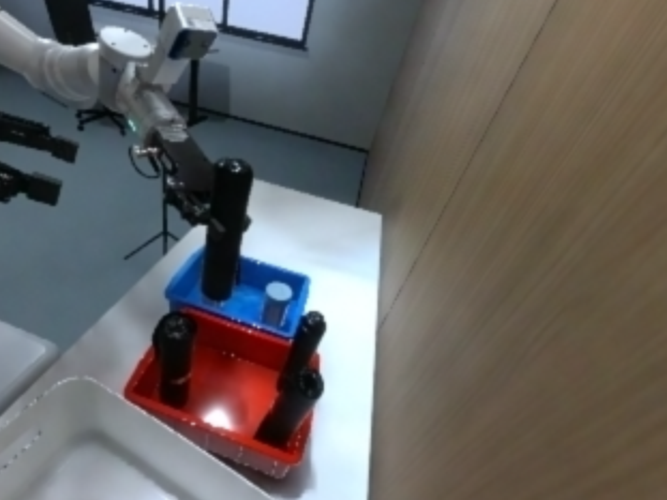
In this image, the depth of pixel (629, 277) is roughly 227 millimetres.
In camera coordinates, pixel (284, 224) has a depth of 989 millimetres.
Weighing pixel (354, 350) against pixel (136, 104) for camera distance, the nearer is pixel (136, 104).
Pixel (511, 20) appears at a camera distance of 594 millimetres.
The camera is separated from pixel (509, 142) by 442 millimetres.
From where the picture was taken, pixel (267, 353) is about 543 millimetres away.
